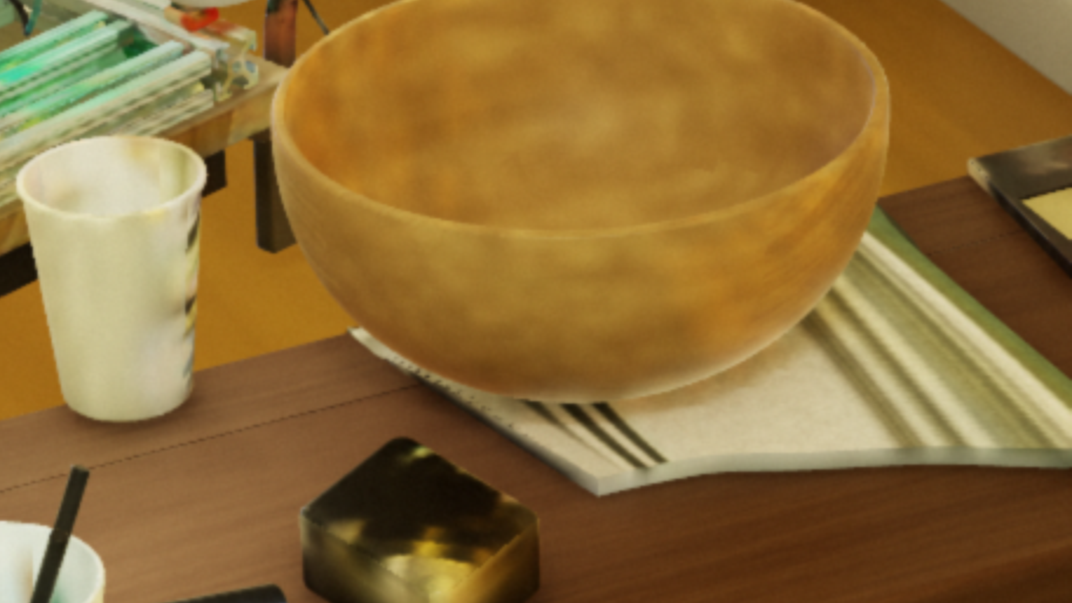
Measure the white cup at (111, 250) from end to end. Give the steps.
True size ≈ 13.2 cm
Opposite edges: (111, 136), (111, 421)
Size in the image = 421 − 136 = 285 px
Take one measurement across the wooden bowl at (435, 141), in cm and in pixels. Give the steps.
True size ≈ 26.7 cm
Opposite edges: (279, 185), (881, 185)
Size in the image = 881 − 279 = 602 px
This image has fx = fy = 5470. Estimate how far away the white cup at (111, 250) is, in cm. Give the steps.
Distance = focal length × true size ÷ size in the image = 5470 × 13.2 ÷ 285 = 253.3 cm
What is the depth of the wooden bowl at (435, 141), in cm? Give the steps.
Distance = focal length × true size ÷ size in the image = 5470 × 26.7 ÷ 602 = 242.6 cm
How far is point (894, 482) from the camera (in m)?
2.425
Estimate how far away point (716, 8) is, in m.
2.579
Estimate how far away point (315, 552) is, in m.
2.356
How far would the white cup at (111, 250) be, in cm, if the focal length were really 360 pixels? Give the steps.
Distance = focal length × true size ÷ size in the image = 360 × 13.2 ÷ 285 = 16.7 cm
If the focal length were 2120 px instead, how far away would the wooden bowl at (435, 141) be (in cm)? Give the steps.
Distance = focal length × true size ÷ size in the image = 2120 × 26.7 ÷ 602 = 94.0 cm
